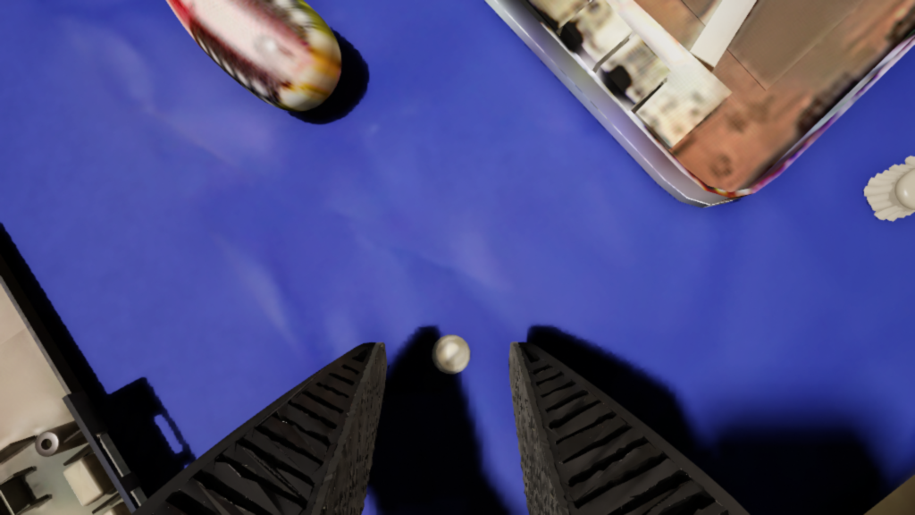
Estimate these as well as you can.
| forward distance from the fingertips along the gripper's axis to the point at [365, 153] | 0.06 m |
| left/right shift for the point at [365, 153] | 0.03 m to the left |
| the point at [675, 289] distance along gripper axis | 0.03 m |
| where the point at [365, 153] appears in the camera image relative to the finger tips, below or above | above |
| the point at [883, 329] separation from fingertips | 0.14 m |
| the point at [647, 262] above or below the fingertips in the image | above |
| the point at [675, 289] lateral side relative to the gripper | right |
